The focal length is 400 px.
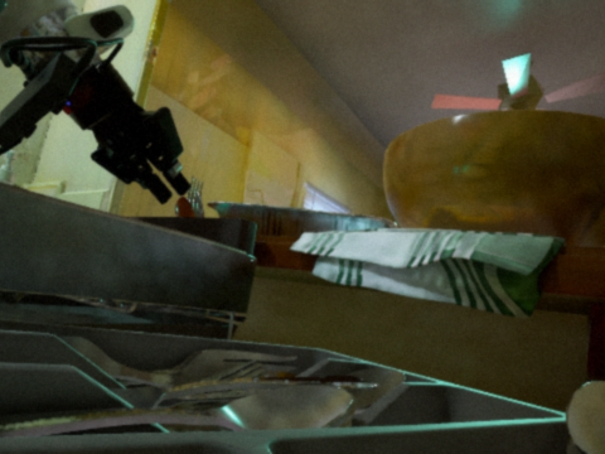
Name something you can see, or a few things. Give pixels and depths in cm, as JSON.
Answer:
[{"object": "striped towel", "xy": [488, 271], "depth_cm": 34.6}]

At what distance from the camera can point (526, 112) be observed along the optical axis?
393mm

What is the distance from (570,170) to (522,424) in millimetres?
302

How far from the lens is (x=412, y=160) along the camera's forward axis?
0.456 meters

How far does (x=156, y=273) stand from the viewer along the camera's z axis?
0.339 meters

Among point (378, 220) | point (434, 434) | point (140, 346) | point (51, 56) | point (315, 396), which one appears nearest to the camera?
point (434, 434)

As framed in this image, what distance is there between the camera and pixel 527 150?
38.6cm

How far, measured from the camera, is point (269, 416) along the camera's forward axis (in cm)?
17.4

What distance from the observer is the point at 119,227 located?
30.7 cm

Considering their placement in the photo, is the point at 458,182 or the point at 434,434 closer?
the point at 434,434

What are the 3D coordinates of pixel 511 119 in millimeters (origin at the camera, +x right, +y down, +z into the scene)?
(198, -103, 396)

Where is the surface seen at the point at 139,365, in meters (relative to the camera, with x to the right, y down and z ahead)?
(-0.102, 0.086, 0.243)

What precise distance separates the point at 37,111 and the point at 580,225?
521mm

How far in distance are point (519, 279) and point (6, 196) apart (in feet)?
1.233

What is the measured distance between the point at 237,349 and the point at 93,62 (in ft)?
1.143

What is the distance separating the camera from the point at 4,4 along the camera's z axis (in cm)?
35.5

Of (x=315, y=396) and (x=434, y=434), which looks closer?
(x=434, y=434)

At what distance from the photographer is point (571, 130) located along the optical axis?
0.383 m
